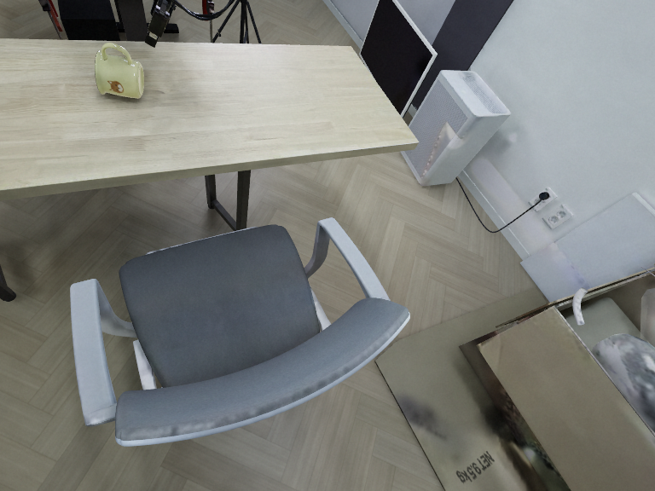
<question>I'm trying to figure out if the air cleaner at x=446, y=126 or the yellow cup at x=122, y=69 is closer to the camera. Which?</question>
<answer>yellow cup</answer>
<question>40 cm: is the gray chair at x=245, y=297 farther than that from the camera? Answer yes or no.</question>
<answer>yes</answer>
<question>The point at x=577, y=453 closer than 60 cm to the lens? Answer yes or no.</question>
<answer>no</answer>
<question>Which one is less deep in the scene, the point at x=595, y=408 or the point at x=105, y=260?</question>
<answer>point at x=595, y=408</answer>
